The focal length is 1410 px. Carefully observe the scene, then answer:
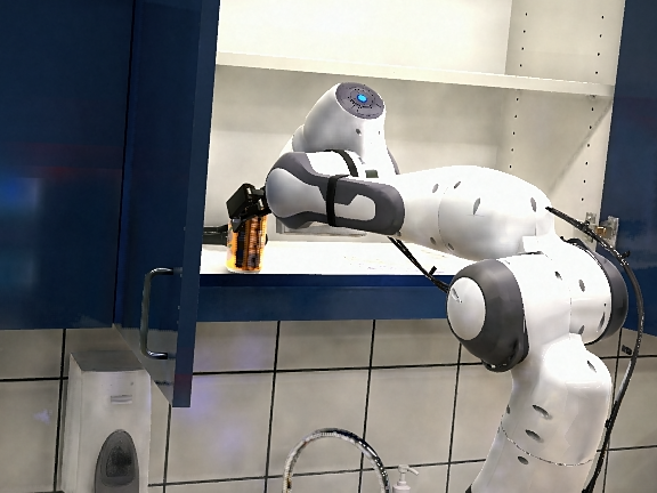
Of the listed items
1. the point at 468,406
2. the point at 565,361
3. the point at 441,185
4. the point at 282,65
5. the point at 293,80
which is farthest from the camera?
the point at 468,406

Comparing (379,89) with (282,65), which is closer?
(282,65)

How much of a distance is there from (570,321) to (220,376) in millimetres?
1119

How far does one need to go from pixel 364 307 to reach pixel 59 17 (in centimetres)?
67.7

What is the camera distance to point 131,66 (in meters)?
2.004

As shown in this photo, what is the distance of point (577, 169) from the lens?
2522 mm

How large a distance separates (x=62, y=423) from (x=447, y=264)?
715 millimetres

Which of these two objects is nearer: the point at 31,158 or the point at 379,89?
the point at 31,158

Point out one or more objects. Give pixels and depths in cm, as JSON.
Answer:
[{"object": "faucet spout", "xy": [319, 434], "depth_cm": 250.3}, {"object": "soap dispenser", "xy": [110, 478], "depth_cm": 235.3}, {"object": "cupboard door", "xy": [153, 191], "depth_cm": 180.5}]

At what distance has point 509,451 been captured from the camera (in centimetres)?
154.5

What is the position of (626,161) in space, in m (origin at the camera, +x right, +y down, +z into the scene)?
(0.506, -0.144, 2.397)

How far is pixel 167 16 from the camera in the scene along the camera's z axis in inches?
69.46

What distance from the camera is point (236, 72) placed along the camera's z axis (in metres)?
2.456

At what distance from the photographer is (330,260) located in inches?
93.10

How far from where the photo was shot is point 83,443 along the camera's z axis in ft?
7.710

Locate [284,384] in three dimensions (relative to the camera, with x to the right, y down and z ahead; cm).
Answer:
(-8.1, 25.3, 260.9)

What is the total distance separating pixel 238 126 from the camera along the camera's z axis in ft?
8.118

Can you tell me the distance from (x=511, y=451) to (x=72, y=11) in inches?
34.16
